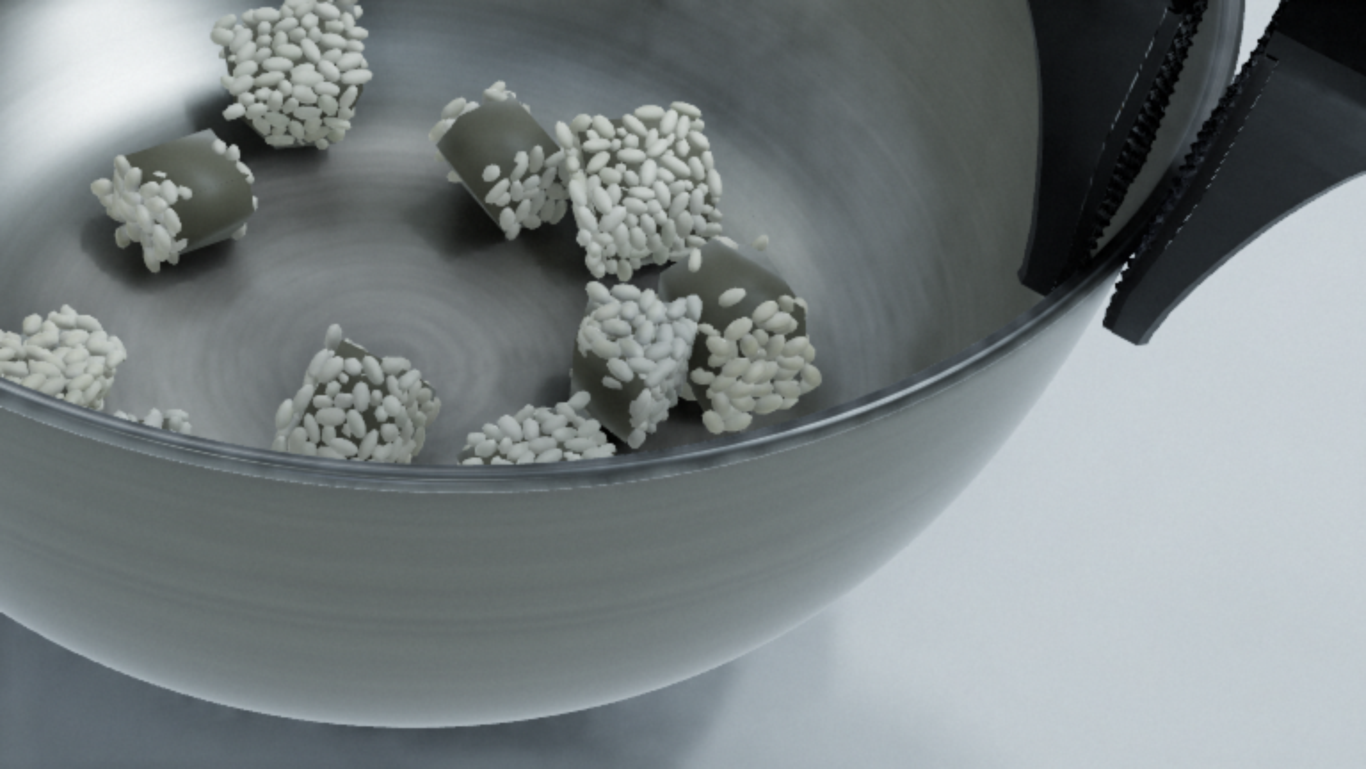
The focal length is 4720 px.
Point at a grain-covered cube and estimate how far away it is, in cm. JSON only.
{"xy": [662, 177], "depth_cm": 68.6}
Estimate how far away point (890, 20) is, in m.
0.70
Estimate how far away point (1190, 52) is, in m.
0.62
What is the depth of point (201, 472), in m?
0.54
